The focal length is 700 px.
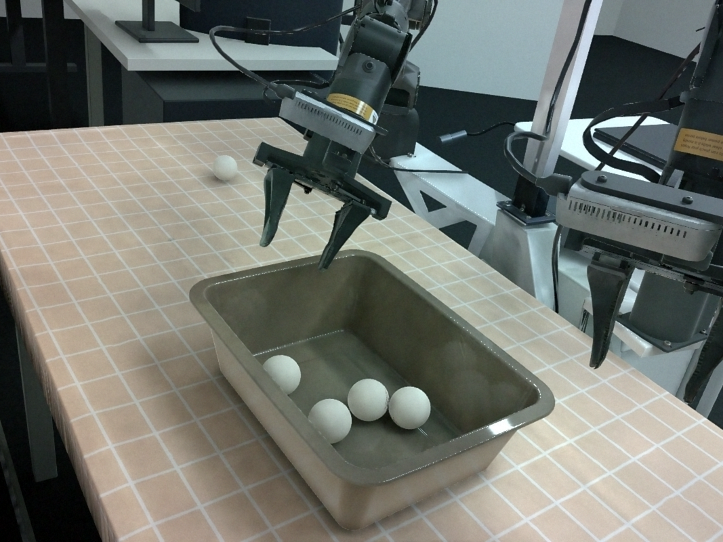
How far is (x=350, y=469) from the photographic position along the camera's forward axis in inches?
19.92

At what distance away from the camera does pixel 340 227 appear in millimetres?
685

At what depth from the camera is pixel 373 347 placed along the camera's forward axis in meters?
0.79

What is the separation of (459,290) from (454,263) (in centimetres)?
7.8

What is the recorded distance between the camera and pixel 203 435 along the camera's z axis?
25.27 inches

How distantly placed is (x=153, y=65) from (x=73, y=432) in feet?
4.35

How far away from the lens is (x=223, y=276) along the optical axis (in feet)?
2.34

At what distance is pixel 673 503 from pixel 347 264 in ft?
1.31

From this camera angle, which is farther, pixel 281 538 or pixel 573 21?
pixel 573 21

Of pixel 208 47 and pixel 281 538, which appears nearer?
pixel 281 538

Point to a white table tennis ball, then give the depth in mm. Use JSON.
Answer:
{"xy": [372, 393], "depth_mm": 666}

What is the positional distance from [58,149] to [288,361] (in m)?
0.71

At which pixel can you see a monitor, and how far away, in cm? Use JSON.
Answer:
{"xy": [157, 28], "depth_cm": 196.2}

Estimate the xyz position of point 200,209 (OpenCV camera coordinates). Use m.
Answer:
(-0.240, -0.093, 1.045)

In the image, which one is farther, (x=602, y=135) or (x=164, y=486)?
(x=602, y=135)

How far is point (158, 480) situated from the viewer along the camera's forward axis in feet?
1.93

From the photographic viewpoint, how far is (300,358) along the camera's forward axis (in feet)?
2.49

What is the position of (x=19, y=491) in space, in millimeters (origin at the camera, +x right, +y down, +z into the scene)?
(-649, 419, 1323)

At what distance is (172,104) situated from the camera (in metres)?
1.72
